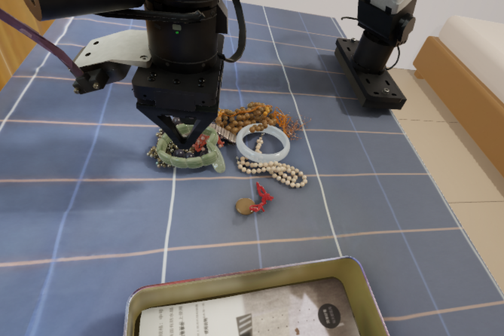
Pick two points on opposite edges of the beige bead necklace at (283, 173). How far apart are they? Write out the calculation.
Real size ≈ 6.8 cm
Endpoints: (258, 165), (307, 181)
Apparent size = √((307 - 258)² + (181 - 165)²) = 52 px
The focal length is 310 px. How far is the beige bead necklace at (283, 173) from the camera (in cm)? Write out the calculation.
Depth = focal length × real size / apparent size = 310 × 6.8 / 52 = 40.5 cm
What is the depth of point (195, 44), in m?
0.25
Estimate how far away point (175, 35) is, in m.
0.24
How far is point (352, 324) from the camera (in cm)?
30.5
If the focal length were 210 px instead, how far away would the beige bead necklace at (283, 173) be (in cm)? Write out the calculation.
Depth = focal length × real size / apparent size = 210 × 6.8 / 52 = 27.5 cm
